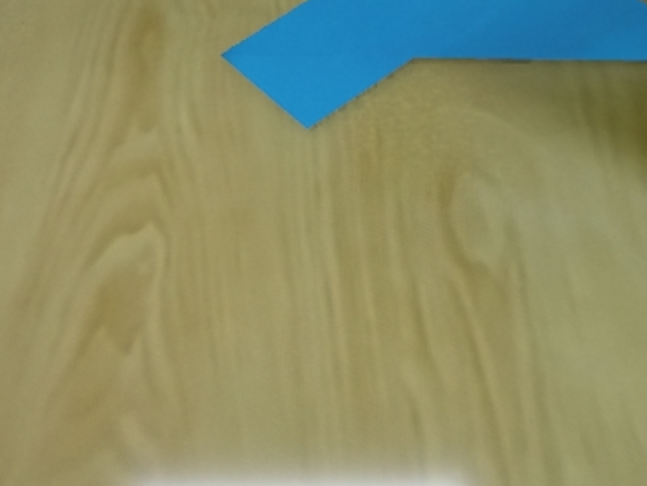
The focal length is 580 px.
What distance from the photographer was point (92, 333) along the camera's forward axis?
0.27m

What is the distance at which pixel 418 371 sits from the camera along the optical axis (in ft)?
0.85

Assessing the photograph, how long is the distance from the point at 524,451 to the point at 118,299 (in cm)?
19.0

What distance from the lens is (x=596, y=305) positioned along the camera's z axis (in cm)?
27.5

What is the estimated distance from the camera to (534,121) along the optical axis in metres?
0.33

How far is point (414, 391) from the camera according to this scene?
0.26m

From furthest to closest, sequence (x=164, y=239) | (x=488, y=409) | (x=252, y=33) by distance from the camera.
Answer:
1. (x=252, y=33)
2. (x=164, y=239)
3. (x=488, y=409)

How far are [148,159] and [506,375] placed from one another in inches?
8.40

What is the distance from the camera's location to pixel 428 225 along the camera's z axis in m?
0.30

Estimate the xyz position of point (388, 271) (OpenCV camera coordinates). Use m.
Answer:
(0.029, 0.013, 0.285)

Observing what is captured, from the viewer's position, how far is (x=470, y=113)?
333 millimetres

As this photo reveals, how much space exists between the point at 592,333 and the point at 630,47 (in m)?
0.18

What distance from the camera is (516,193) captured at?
0.31 meters

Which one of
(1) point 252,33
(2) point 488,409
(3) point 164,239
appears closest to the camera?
(2) point 488,409

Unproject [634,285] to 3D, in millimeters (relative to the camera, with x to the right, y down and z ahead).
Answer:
(135, 18, 280)

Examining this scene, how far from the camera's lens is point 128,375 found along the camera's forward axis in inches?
10.24

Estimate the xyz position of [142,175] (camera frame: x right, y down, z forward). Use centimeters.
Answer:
(-10.2, -3.8, 31.7)

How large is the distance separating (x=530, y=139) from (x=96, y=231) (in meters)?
0.23

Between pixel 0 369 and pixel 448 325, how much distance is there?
20.9 centimetres

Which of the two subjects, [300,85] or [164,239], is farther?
[300,85]

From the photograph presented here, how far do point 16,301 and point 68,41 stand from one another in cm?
19.4
